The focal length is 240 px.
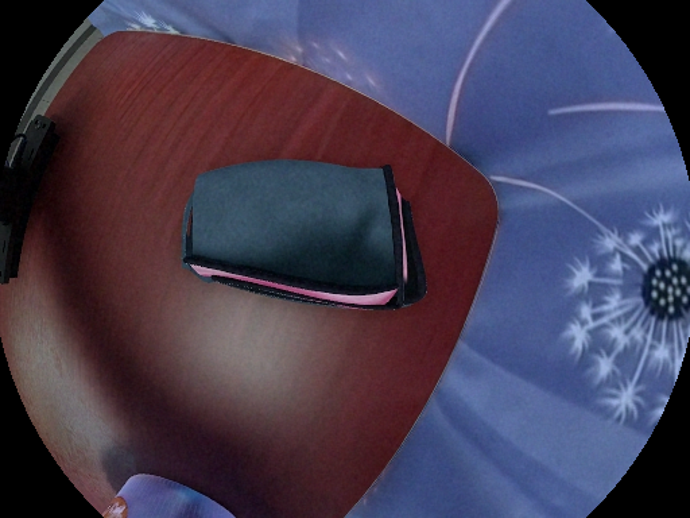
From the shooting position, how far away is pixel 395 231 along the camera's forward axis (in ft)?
0.528

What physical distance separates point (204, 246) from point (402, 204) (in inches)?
5.74

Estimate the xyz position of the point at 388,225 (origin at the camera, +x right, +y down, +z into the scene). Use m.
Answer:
(0.030, -0.022, 0.163)

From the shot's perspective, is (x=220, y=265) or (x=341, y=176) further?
(x=341, y=176)

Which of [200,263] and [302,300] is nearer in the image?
[200,263]

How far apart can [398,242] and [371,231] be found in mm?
20

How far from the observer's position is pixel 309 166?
15.3 centimetres

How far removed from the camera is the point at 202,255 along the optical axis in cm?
14.0

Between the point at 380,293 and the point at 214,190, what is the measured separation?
129 mm

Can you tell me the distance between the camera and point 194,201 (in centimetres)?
13.6

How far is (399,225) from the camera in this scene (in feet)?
0.530

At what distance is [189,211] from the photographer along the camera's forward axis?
0.142 meters

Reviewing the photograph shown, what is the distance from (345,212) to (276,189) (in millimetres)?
47

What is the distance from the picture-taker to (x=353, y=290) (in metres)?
0.152

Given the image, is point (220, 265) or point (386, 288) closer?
point (220, 265)

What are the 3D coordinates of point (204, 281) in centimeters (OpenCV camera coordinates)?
(-10.3, 1.6, 15.7)

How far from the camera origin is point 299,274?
0.152m

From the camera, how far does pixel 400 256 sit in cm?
16.1

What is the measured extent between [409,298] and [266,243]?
11.0cm

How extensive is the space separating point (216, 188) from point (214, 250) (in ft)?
0.133

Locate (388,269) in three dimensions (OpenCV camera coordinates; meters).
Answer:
(0.030, 0.007, 0.164)
